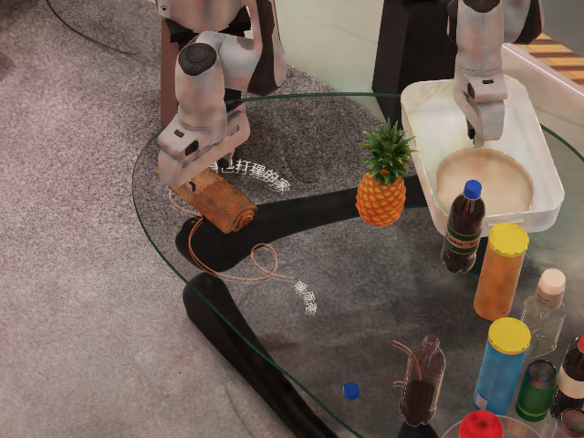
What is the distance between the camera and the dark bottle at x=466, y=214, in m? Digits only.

3.25

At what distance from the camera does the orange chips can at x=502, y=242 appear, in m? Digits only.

3.18

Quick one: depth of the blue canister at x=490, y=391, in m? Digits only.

3.13

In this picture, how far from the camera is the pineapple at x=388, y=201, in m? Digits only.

3.37

